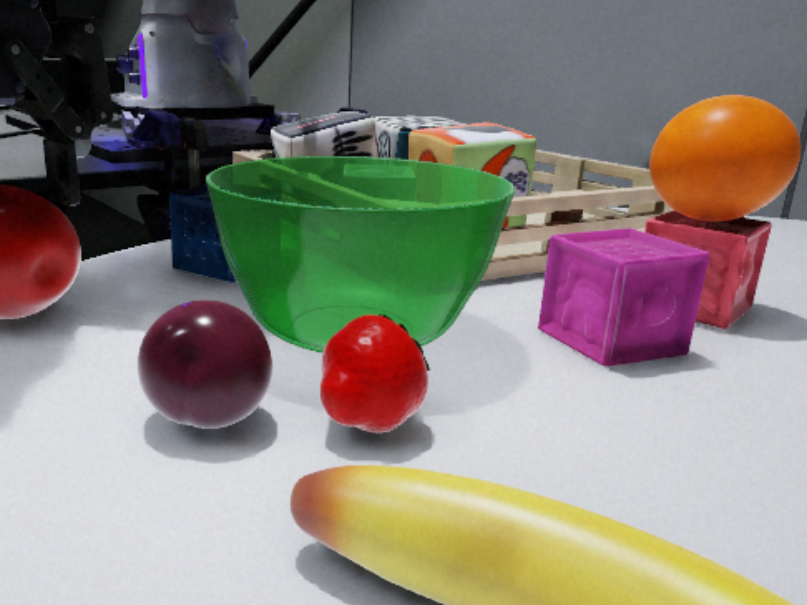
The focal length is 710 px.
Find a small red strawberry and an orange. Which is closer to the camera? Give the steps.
Small red strawberry: at (359, 391), depth ≈ 26.4 cm
Orange: at (753, 153), depth ≈ 37.1 cm
Depths: 26.4 < 37.1
Answer: small red strawberry
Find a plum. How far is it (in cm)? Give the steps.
Pixel: (181, 373)
Edge pixels: (138, 364), (271, 364)
Size in the image = 271 − 138 = 133 px
True size ≈ 5.1 cm
Distance from the camera = focal length × true size ÷ size in the image = 710 × 5.1 ÷ 133 = 27.2 cm
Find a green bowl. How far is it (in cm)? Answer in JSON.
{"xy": [316, 240], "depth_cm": 29.8}
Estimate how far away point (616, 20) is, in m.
1.418
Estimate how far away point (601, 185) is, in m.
0.650
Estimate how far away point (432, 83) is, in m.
1.854
